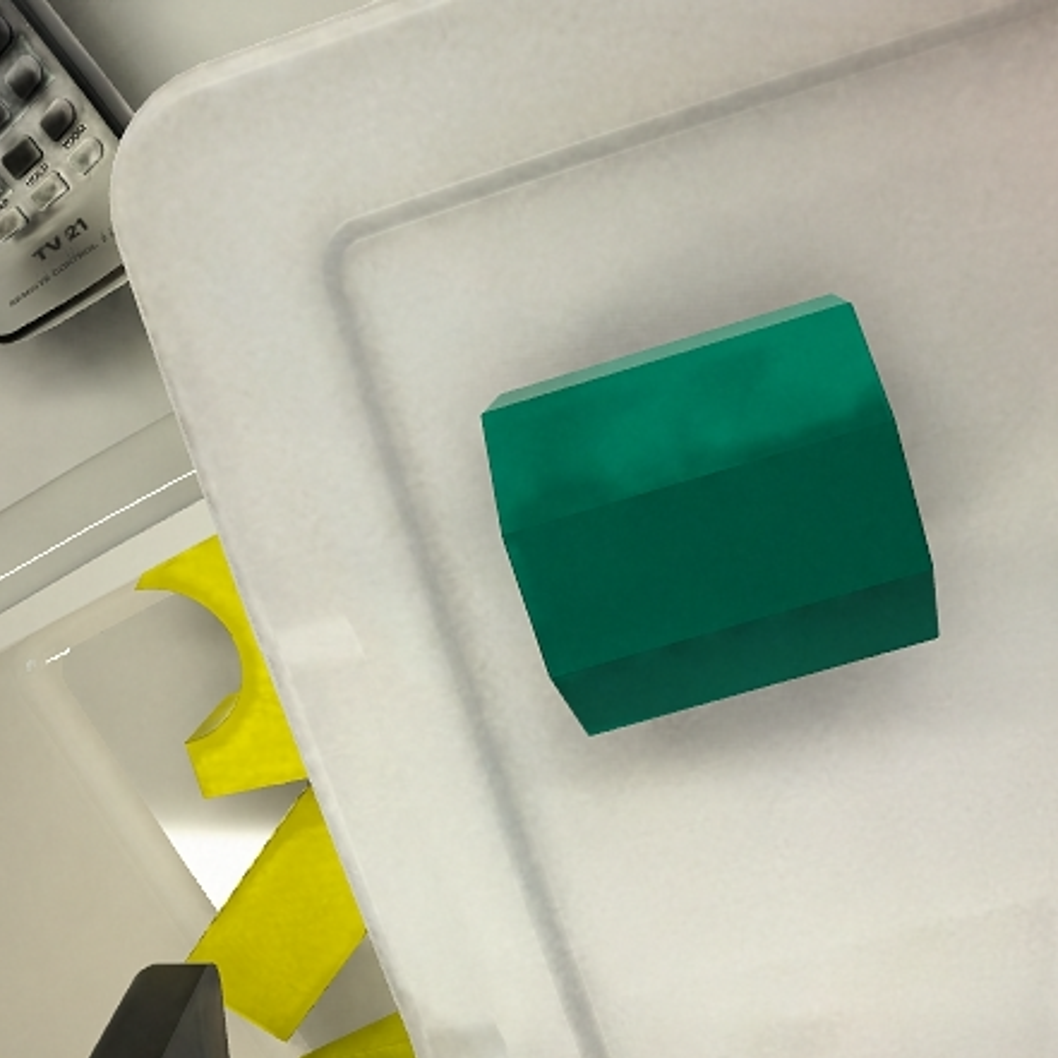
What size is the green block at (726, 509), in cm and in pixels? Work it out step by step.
Actual size ≈ 4.0 cm
Opposite edges: (513, 570), (906, 459)
Size in pixels = √((906 − 513)² + (570 − 459)²) = 408 px
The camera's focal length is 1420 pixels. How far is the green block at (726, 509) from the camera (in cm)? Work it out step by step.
Distance = focal length × actual size ÷ size in pixels = 1420 × 4.0 ÷ 408 = 13.9 cm
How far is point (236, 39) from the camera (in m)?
0.284
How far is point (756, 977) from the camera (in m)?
0.194
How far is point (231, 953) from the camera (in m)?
0.315
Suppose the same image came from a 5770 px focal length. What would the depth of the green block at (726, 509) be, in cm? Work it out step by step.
Distance = focal length × actual size ÷ size in pixels = 5770 × 4.0 ÷ 408 = 56.6 cm
